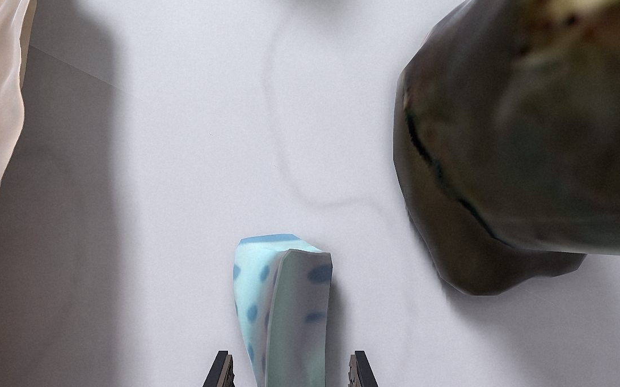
sensor-to-small curved block at pixel (288, 366) distance (cm): 14.4
the point at (333, 149) observed depth (cm): 18.8
the point at (618, 288) distance from the small curved block at pixel (288, 366) (cm): 19.7
far object the point at (431, 14) vs the point at (435, 259): point at (431, 14)
sensor-to-point at (618, 288) distance (cm): 18.8
the point at (4, 135) camera distance (cm): 12.7
